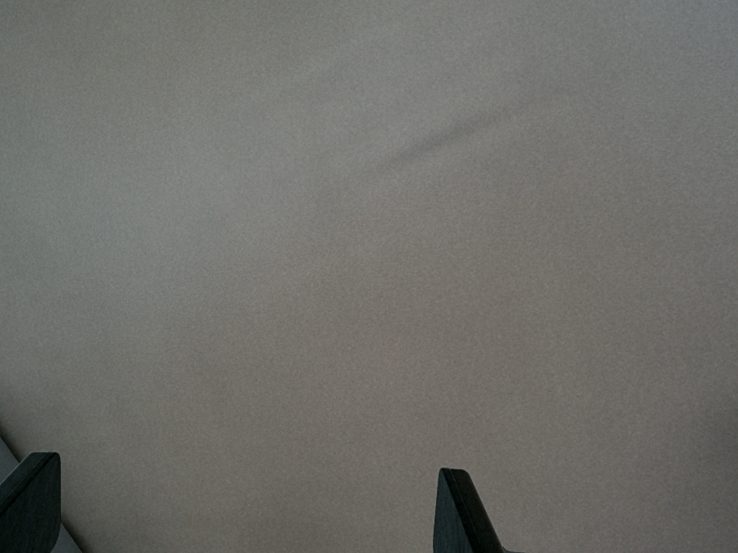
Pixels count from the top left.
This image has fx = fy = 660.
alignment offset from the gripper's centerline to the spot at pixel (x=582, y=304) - Right: 183 mm / down: 20 mm.
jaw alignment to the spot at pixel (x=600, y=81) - Right: 190 mm / up: 120 mm.
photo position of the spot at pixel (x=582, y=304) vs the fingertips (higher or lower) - Higher.
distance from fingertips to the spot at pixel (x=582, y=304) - 315 mm.
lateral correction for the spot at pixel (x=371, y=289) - Right.
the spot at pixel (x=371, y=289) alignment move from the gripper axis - Right: 53 mm / down: 23 mm.
